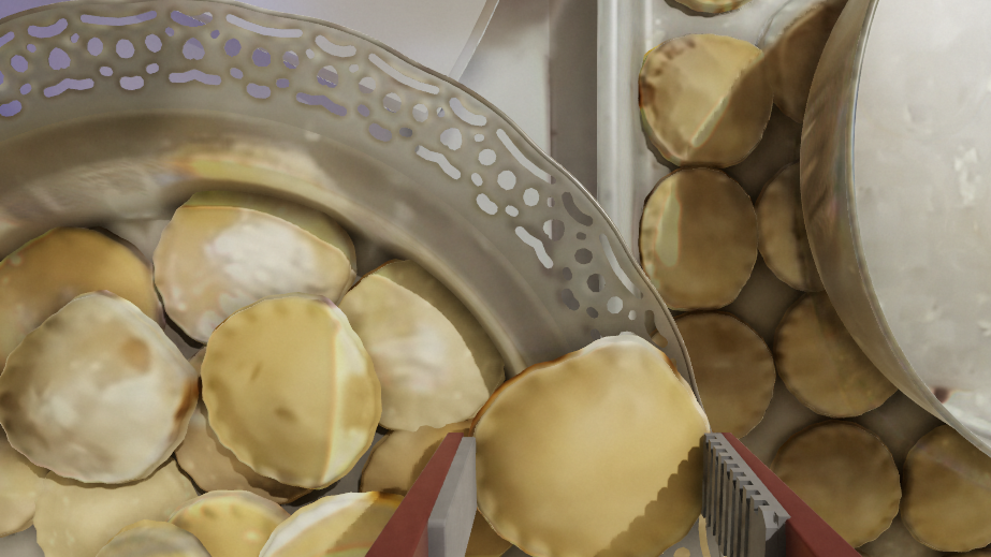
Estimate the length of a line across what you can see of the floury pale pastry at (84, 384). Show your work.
Physical size ~ 5.0 cm
Opposite edges: (25, 336), (170, 455)
Size in pixels = sqrt((170 - 25)**2 + (455 - 336)**2) = 188 px
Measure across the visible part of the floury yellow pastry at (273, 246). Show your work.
Physical size ~ 5.7 cm
Opposite edges: (154, 282), (341, 227)
Size in pixels = sqrt((341 - 154)**2 + (282 - 227)**2) = 195 px
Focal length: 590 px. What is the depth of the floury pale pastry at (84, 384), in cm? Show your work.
Distance = focal length * physical size / size in pixels = 590 * 5.0 / 188 = 15.7 cm
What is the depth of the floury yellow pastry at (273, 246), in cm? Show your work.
Distance = focal length * physical size / size in pixels = 590 * 5.7 / 195 = 17.2 cm
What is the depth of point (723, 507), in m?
0.122
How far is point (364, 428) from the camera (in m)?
0.164
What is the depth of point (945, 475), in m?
0.246
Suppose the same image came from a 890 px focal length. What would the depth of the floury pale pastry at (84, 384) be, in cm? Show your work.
Distance = focal length * physical size / size in pixels = 890 * 5.0 / 188 = 23.7 cm
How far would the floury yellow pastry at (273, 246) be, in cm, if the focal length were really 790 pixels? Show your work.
Distance = focal length * physical size / size in pixels = 790 * 5.7 / 195 = 23.1 cm
